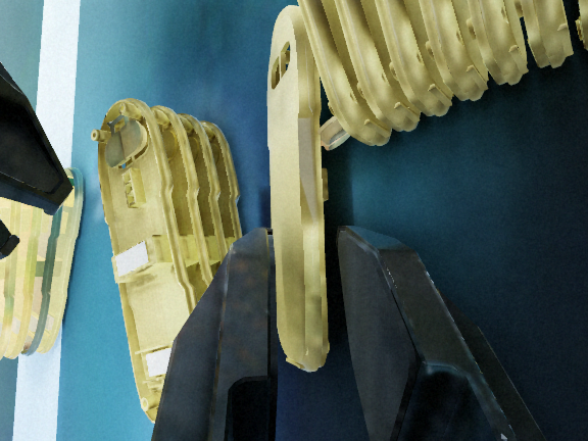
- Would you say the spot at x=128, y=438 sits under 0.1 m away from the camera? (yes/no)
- no
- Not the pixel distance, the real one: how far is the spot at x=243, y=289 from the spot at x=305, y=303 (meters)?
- roughly 0.03 m
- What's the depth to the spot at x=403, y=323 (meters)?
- roughly 0.06 m
